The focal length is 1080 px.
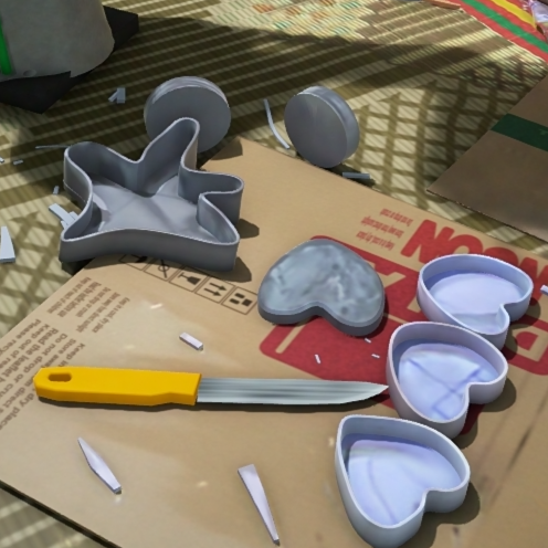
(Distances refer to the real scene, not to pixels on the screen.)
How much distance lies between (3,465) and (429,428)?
0.838ft

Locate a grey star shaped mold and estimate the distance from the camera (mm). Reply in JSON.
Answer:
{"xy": [137, 217], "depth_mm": 817}

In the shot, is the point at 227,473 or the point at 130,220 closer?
the point at 227,473

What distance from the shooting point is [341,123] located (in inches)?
33.51

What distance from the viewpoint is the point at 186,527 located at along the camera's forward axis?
618mm

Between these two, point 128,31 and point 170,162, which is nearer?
point 170,162

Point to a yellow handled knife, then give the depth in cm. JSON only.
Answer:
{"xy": [65, 386], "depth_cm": 68.1}

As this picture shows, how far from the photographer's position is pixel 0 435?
663 millimetres

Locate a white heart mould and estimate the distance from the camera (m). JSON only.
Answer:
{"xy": [455, 293], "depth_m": 0.770}

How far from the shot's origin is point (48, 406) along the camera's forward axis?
68.3cm

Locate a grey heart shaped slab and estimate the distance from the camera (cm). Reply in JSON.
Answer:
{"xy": [313, 276], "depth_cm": 76.8}

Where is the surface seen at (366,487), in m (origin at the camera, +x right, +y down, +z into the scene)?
(0.054, 0.125, 0.638)

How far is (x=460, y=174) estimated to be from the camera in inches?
35.13

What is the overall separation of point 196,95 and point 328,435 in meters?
0.33

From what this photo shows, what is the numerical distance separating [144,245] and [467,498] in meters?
0.30

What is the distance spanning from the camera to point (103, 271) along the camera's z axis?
78.1 cm

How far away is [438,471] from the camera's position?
0.65 m

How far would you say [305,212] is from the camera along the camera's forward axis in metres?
0.84

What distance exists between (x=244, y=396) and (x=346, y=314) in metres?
0.10

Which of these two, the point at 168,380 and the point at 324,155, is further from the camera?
the point at 324,155

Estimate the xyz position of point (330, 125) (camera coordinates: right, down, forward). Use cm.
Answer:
(4.5, -11.8, 86.1)
